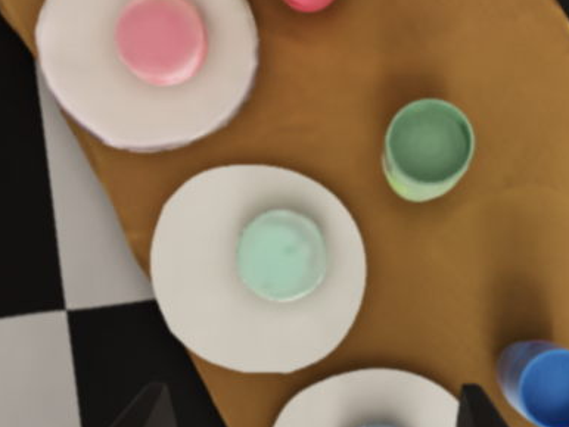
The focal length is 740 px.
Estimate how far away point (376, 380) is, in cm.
25.3
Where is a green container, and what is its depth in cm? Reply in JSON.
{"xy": [437, 139], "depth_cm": 22.1}
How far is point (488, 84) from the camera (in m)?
0.26
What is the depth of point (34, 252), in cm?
26.5
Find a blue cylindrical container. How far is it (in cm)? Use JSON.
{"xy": [556, 398], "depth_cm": 21.5}
